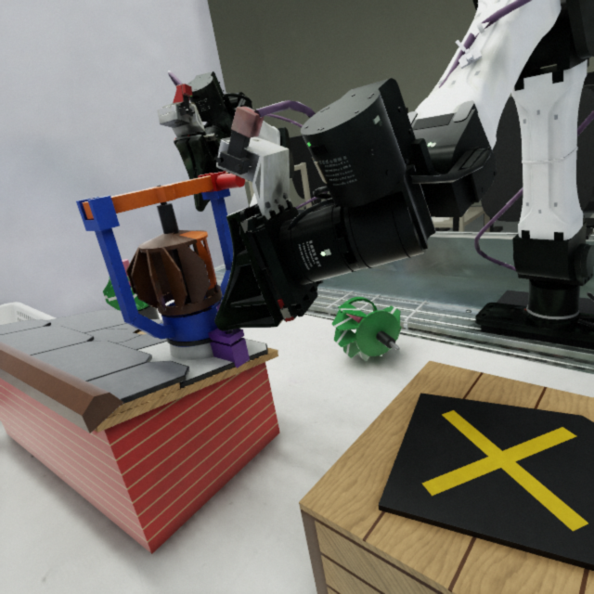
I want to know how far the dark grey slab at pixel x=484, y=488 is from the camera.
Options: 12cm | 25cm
25cm
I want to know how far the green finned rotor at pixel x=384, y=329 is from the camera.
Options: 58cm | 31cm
58cm
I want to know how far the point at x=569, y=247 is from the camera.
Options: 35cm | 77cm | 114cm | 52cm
52cm
